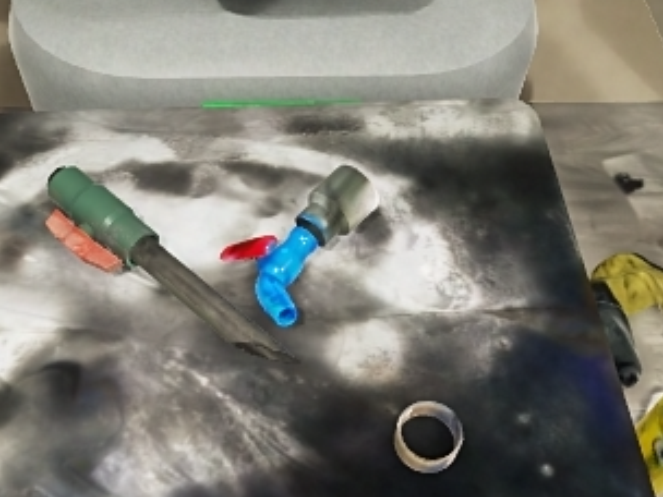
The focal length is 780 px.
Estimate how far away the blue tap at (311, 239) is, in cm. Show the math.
Physical span ~ 12.1 cm
Opposite edges: (255, 288), (372, 187)
Span in the image = sqrt((372 - 255)**2 + (288 - 187)**2) = 155 px
Depth = focal length * physical span / span in the image = 780 * 12.1 / 155 = 60.9 cm
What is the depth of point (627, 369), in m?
0.857
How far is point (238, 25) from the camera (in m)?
0.767
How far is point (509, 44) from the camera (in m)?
0.797
